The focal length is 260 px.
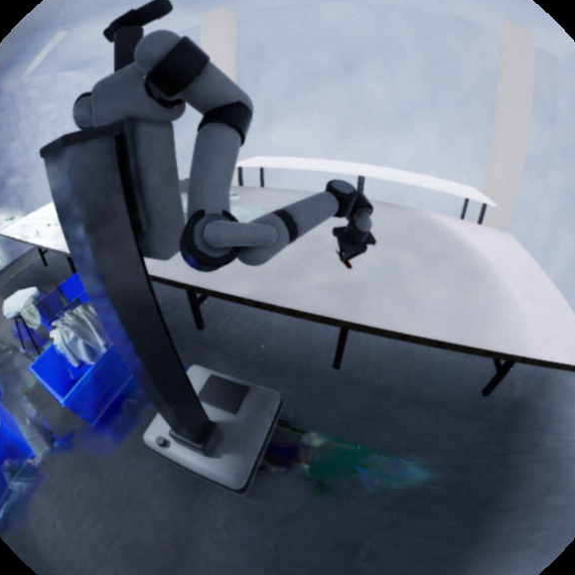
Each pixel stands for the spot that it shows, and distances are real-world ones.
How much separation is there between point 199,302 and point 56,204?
1278 millimetres

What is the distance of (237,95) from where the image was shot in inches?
14.12

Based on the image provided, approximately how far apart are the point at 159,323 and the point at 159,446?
0.656 m

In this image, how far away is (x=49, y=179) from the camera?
0.929ft

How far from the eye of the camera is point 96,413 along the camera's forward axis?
101.4 cm

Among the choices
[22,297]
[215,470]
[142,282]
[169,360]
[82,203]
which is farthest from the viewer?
[22,297]

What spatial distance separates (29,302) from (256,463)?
162.4 centimetres

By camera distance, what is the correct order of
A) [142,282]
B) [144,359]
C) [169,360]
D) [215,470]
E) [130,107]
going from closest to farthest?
[130,107] < [142,282] < [144,359] < [169,360] < [215,470]

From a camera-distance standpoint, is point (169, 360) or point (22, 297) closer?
point (169, 360)

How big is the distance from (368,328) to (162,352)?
0.512 metres

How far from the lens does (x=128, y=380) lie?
125.9 cm

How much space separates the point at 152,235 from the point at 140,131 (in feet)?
0.668

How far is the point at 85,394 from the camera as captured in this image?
0.935 m

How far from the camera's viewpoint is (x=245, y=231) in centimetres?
34.8

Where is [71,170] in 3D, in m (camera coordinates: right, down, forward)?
(-0.315, -0.172, 0.262)

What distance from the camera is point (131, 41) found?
264 millimetres

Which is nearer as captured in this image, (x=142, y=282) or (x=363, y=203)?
(x=142, y=282)

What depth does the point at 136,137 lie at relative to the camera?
34.8cm

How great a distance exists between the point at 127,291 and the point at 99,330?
3.764ft

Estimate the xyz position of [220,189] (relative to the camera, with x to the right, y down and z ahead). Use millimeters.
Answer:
(-97, -144, 357)

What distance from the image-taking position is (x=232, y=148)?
0.368 m

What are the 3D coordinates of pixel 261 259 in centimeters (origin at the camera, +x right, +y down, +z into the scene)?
(-3.9, -4.2, 39.5)

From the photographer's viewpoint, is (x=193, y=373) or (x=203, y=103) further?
(x=193, y=373)
